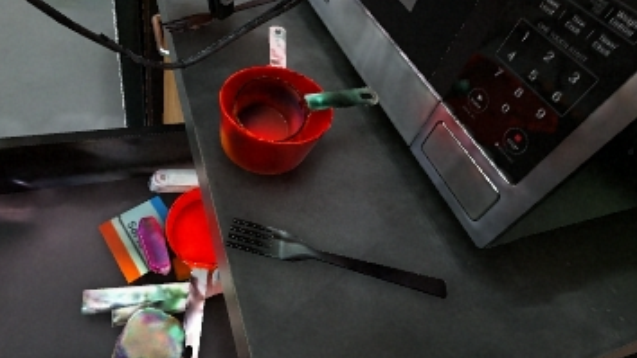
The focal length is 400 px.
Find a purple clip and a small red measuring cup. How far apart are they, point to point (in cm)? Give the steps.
Purple clip: at (157, 259), depth ≈ 36.7 cm
Small red measuring cup: at (265, 119), depth ≈ 34.3 cm
Offset across the image ≈ 16.1 cm
Depth offset = 36.7 − 34.3 = 2.4 cm
Total distance = √(offset across the image² + depth offset²) = √(16.1² + 2.4²) = 16.3 cm
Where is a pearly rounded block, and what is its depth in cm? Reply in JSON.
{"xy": [157, 340], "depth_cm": 32.0}
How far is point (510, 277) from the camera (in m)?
0.307
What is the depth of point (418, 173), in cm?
36.5
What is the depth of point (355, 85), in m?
0.439
